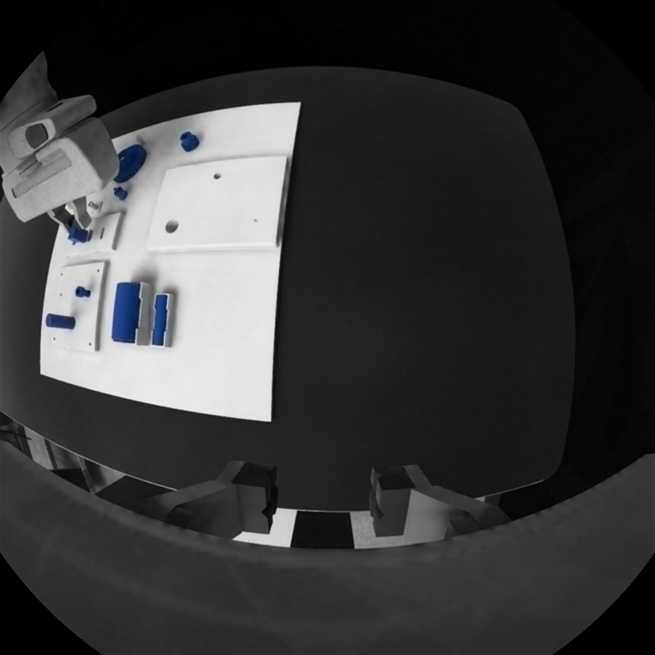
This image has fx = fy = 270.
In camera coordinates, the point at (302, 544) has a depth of 46 centimeters.
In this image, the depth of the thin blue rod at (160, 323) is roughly 24 centimeters.
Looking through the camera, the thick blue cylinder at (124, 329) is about 22 centimeters away.
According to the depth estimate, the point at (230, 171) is 25 centimeters from the camera.
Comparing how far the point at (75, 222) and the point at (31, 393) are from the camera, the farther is the point at (31, 393).
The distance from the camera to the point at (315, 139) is 27 centimeters.
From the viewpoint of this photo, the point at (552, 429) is 25 centimeters away.
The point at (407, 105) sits 28 centimeters from the camera.
